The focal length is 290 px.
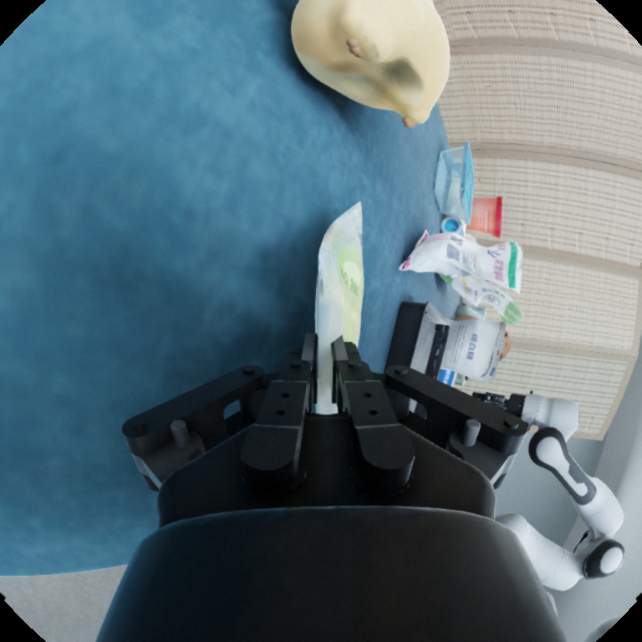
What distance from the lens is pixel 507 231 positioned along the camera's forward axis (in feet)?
3.769

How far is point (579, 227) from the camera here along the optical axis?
91.5 cm

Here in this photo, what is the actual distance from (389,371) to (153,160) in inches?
5.35

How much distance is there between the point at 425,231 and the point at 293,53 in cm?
33.6

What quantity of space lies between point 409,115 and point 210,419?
0.697 ft

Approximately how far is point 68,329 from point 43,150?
72 millimetres

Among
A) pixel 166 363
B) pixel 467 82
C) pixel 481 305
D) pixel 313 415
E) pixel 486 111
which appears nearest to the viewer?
pixel 313 415

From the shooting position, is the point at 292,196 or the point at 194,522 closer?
the point at 194,522

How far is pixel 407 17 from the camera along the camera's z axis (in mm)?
88

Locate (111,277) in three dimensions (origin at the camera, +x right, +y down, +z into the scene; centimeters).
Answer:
(-8.7, -1.8, 9.9)

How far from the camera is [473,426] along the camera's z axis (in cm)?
7.4

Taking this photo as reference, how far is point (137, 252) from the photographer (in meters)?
0.107

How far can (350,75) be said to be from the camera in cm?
13.4

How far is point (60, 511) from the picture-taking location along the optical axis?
0.258 feet

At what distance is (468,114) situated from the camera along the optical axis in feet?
2.899

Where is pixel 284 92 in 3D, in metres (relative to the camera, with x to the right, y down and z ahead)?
(-0.024, -0.149, 0.148)

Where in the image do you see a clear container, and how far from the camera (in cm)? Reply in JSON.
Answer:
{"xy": [451, 163], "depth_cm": 43.2}

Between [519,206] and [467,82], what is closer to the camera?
[467,82]
